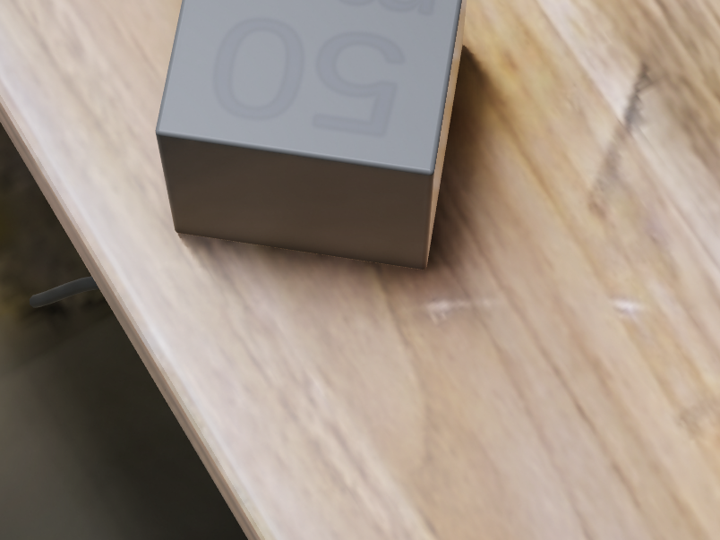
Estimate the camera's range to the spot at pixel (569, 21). 508 mm
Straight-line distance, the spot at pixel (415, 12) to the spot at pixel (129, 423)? 920 mm
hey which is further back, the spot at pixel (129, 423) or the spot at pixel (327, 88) the spot at pixel (129, 423)
